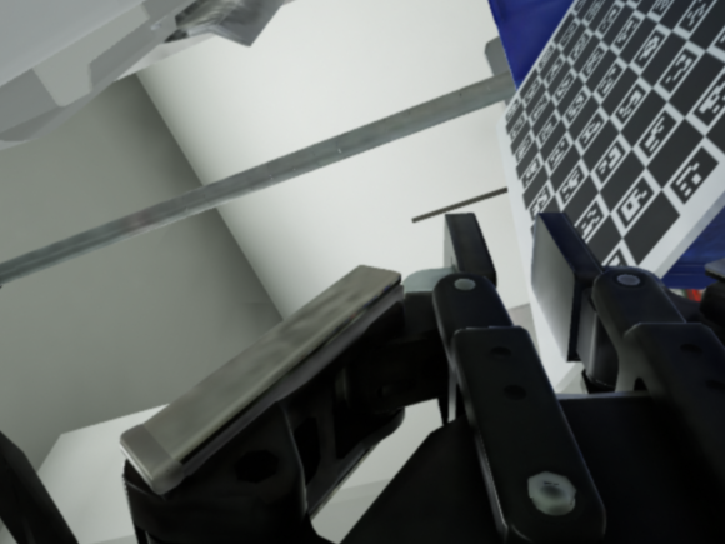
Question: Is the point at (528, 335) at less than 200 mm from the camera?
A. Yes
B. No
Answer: A.

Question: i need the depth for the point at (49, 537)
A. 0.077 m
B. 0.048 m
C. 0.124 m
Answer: A.

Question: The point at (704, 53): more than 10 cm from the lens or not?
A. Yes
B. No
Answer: A.

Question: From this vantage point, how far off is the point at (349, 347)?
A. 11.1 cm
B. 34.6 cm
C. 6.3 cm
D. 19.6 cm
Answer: A.

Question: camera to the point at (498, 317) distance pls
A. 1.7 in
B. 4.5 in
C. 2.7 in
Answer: B.

